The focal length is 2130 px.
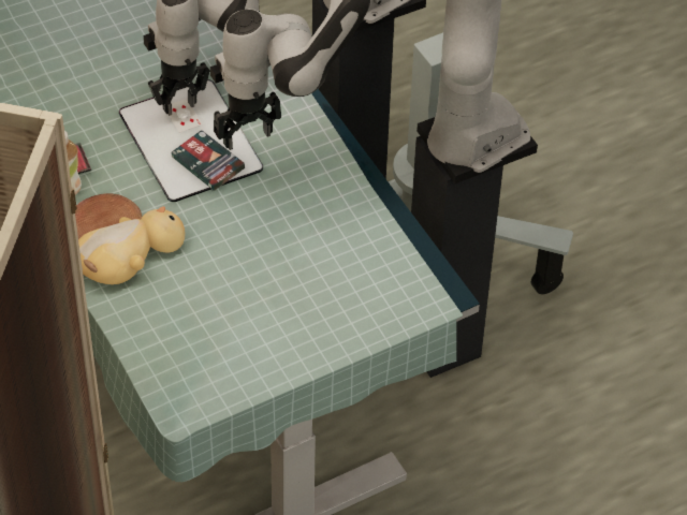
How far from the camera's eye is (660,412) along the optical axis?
5051mm

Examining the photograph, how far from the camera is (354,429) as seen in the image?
196.95 inches

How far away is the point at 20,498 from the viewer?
3.469 meters

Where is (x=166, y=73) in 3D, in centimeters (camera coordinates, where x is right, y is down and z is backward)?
(-37.2, -38.8, -448.7)

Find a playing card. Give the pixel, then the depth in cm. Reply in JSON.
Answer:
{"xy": [184, 127], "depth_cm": 461.4}

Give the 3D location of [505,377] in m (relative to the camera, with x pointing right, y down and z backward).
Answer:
(0.388, 0.287, -5.108)

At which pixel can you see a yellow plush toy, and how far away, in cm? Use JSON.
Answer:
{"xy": [160, 230], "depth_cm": 433.9}

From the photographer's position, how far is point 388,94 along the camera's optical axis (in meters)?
5.071

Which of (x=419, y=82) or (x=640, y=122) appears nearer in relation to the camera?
(x=419, y=82)

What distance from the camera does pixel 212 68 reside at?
4299 millimetres

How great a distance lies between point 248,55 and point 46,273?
0.919 m

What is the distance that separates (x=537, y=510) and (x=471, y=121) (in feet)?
3.188

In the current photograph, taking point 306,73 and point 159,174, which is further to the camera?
point 159,174

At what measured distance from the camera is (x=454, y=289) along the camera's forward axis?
4357 millimetres

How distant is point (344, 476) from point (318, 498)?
83 mm

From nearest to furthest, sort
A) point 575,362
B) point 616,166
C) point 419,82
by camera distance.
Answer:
point 419,82 → point 575,362 → point 616,166

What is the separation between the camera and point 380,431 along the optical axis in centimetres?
500.0

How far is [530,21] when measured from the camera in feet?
19.279

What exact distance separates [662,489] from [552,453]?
0.268m
